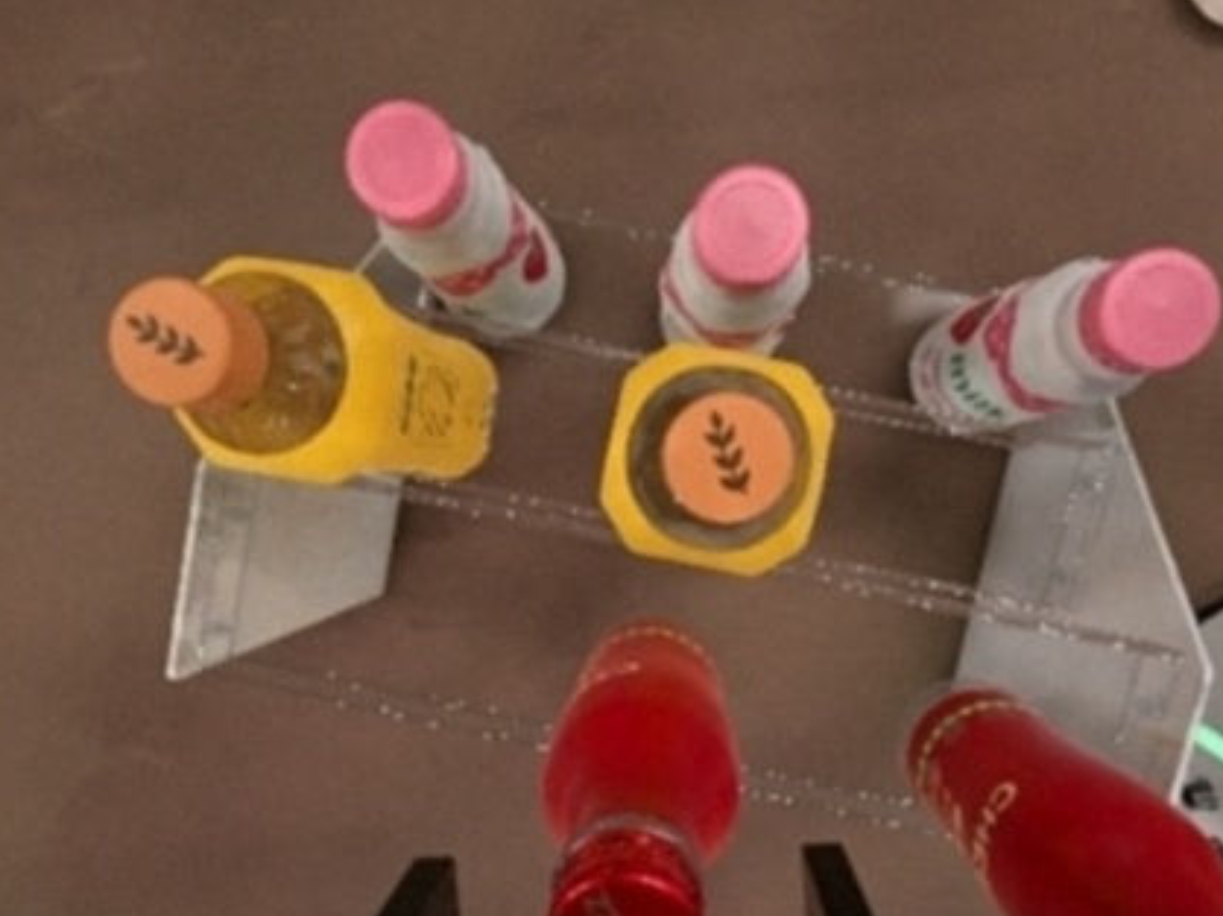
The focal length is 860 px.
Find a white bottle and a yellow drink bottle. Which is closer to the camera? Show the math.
White bottle: at (978, 352), depth ≈ 38.2 cm
Yellow drink bottle: at (308, 399), depth ≈ 23.1 cm
Comparison: 23.1 < 38.2
Closer: yellow drink bottle
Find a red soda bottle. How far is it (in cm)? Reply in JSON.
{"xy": [1092, 838], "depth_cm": 19.5}
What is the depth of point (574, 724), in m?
0.204
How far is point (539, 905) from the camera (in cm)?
53.3
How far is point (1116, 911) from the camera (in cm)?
18.1
